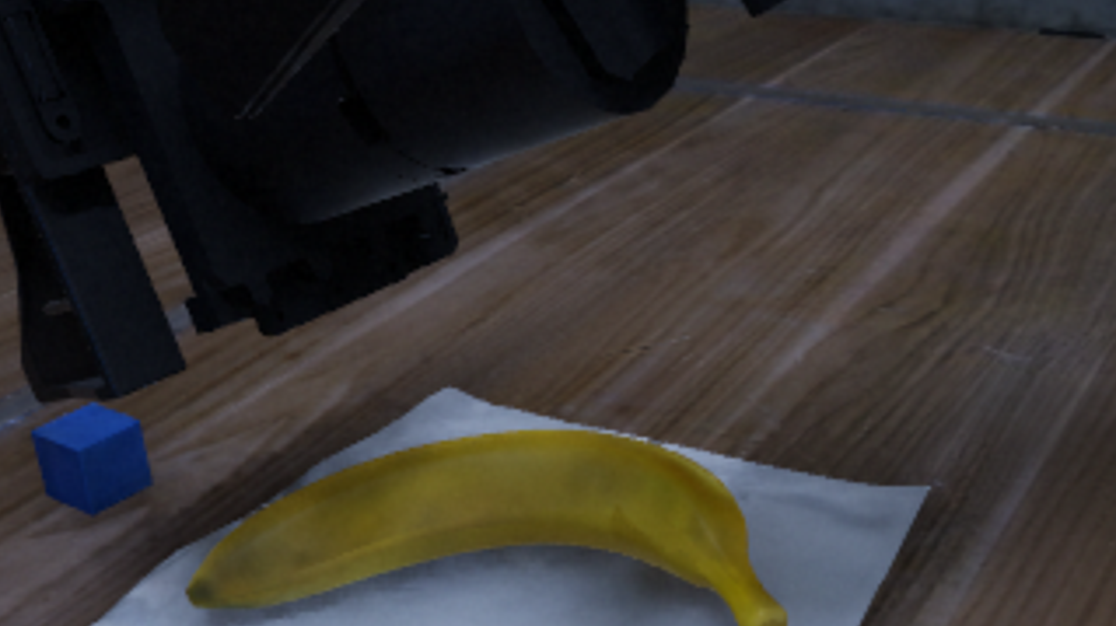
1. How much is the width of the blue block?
3.4 cm
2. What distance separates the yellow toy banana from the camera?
42.7 cm
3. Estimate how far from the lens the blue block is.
47.6 cm
